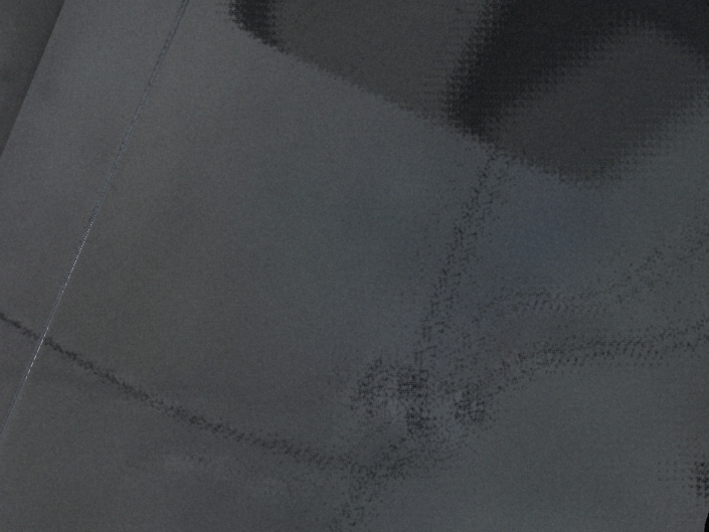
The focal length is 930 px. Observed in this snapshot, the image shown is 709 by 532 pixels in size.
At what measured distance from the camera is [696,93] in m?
0.230

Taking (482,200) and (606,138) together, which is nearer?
(606,138)

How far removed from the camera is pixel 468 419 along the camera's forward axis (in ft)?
0.869

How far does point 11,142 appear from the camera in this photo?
3.996 ft

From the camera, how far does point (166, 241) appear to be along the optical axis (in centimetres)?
54.1

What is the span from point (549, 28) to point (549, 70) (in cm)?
1.6

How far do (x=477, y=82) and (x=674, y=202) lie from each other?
106 millimetres

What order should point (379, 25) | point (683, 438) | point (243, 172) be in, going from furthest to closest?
point (243, 172) > point (379, 25) > point (683, 438)

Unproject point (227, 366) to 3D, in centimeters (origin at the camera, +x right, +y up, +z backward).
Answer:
(-5.6, -4.5, -41.4)

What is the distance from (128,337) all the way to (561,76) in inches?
13.63

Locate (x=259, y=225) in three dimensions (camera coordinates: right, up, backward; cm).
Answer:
(-4.4, 1.9, -43.2)

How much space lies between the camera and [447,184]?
310 mm

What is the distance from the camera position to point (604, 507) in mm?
215

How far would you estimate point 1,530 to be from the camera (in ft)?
2.127

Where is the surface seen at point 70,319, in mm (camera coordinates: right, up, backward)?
(-205, -39, -670)

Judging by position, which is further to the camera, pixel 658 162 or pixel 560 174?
pixel 560 174

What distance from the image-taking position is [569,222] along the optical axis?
0.254 m

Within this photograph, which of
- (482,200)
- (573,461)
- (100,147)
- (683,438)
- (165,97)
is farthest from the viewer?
(100,147)

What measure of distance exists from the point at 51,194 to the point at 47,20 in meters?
0.483

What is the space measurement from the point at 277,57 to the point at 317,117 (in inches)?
3.23

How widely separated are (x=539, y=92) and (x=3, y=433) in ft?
1.940

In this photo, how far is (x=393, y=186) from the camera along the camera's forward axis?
34.0 cm

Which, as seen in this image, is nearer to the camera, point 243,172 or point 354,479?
point 354,479
